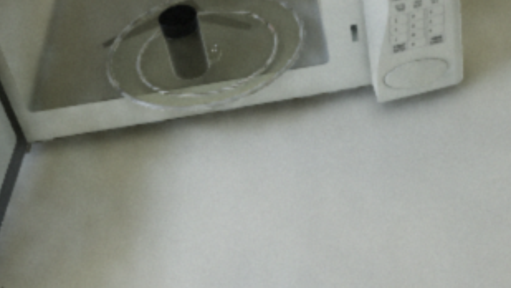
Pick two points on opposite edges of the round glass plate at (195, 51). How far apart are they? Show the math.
Physical size ≈ 23.2 cm
Edges: (107, 74), (304, 25)
Apparent size = √((304 - 107)² + (74 - 25)²) = 203 px
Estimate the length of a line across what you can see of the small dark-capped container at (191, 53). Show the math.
Physical size ≈ 4.1 cm
Edges: (170, 59), (206, 49)
Apparent size = √((206 - 170)² + (59 - 49)²) = 37 px
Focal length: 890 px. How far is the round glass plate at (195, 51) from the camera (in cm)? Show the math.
Depth = focal length × physical size / apparent size = 890 × 23.2 / 203 = 101.7 cm
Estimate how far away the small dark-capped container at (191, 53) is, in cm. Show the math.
Depth = focal length × physical size / apparent size = 890 × 4.1 / 37 = 98.6 cm
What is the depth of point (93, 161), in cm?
101.2
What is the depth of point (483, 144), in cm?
94.9
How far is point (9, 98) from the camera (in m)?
0.995
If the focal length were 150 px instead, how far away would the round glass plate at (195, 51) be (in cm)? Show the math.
Depth = focal length × physical size / apparent size = 150 × 23.2 / 203 = 17.1 cm
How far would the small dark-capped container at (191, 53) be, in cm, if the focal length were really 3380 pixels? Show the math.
Depth = focal length × physical size / apparent size = 3380 × 4.1 / 37 = 374.5 cm
